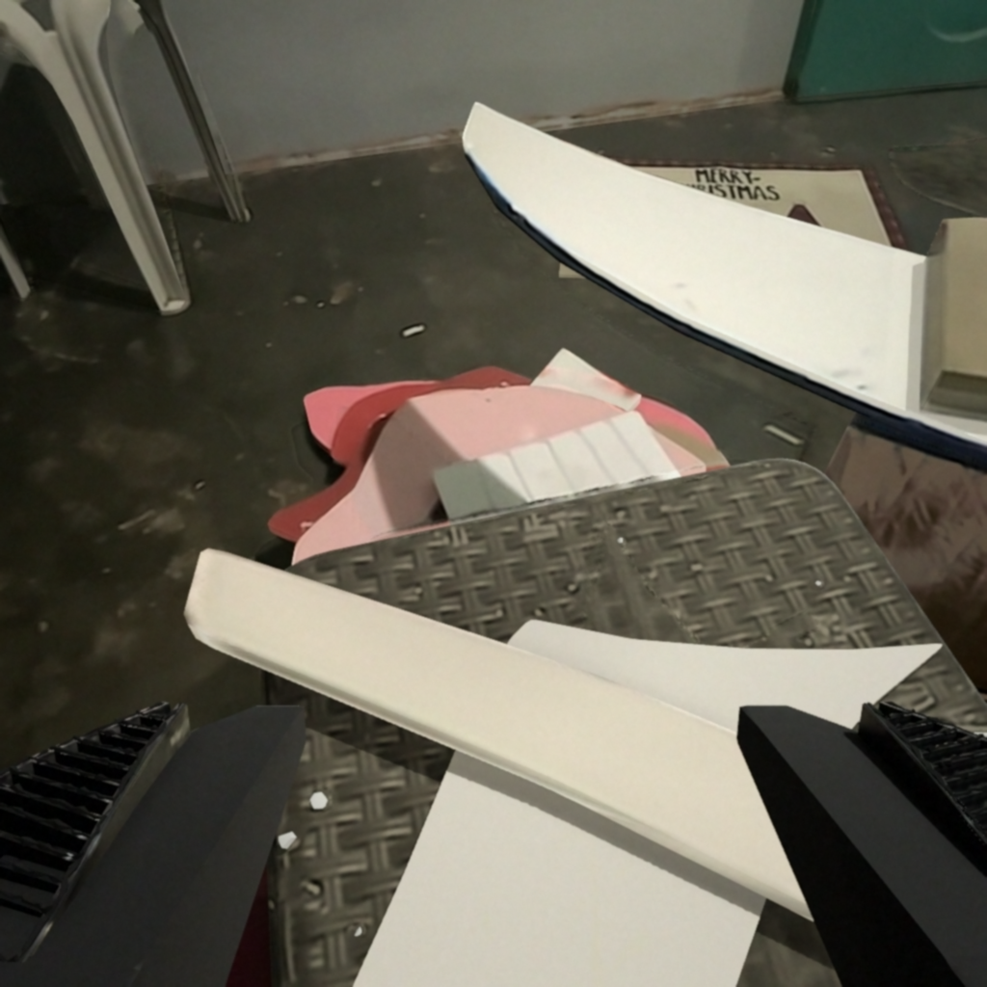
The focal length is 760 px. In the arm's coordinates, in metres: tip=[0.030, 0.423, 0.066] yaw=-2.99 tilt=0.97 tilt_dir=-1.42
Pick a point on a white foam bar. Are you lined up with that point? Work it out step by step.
White foam bar: at (699, 807)
Spot straight below the gripper: (506, 858)
Error right in the image ≈ 0.070 m
Error up in the image ≈ 0.014 m
Image right, in the arm's axes = (cos(yaw), sin(yaw)) = (cos(-2.99), sin(-2.99)) = (-0.989, -0.151)
Image up, in the arm's axes = (-sin(yaw), cos(yaw)) = (0.151, -0.989)
Move = error right × image right + error up × image up = 0.070 × (-0.989, -0.151) + 0.014 × (0.151, -0.989) = (-0.067, -0.024) m
New position = tip + move = (0.030, 0.423) + (-0.067, -0.024) = (-0.037, 0.399) m
Distance to move = √((-0.067)² + (-0.024)²) = 0.071 m
Lined up (within 0.02 m)? 0.071 ≥ 0.02, so no
